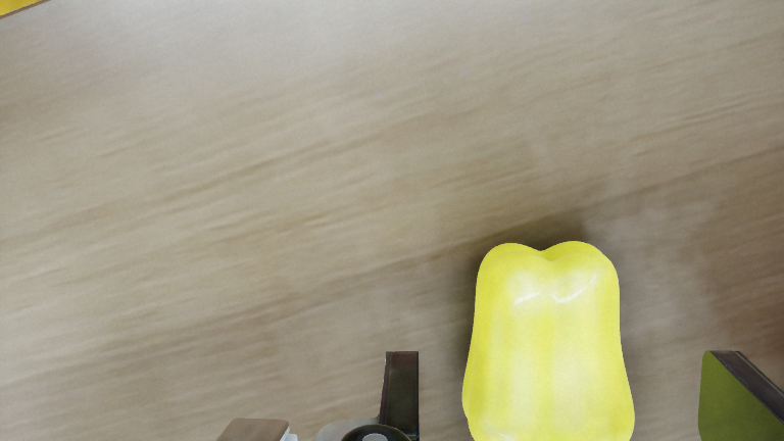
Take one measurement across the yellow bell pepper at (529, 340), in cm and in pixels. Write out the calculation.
Real size ≈ 4.1 cm
Edges: (470, 340), (620, 340)
Apparent size = 620 - 470 = 150 px
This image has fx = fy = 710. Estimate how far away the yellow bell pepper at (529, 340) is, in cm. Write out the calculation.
Distance from the camera = focal length · real size / apparent size = 710 · 4.1 / 150 = 19.4 cm
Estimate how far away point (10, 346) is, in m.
0.229
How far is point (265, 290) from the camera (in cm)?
22.1
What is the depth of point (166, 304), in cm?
22.3
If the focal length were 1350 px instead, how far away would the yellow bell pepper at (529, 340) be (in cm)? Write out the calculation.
Distance from the camera = focal length · real size / apparent size = 1350 · 4.1 / 150 = 36.9 cm
